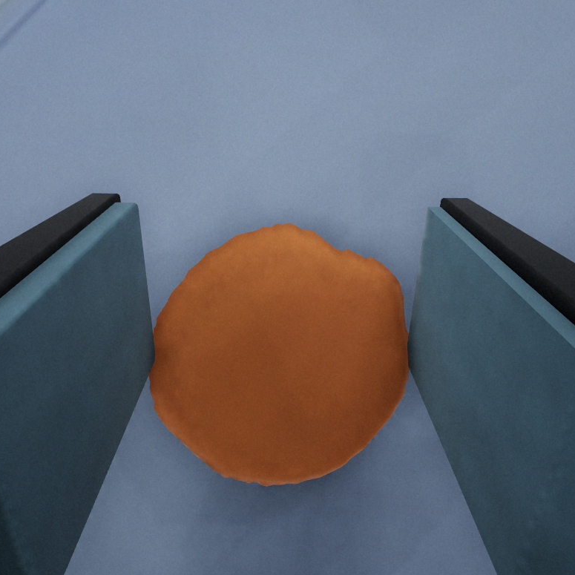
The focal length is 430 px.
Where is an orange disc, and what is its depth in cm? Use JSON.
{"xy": [301, 392], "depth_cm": 7.0}
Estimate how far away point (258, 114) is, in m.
0.118
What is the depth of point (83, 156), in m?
0.115
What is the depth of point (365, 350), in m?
0.071
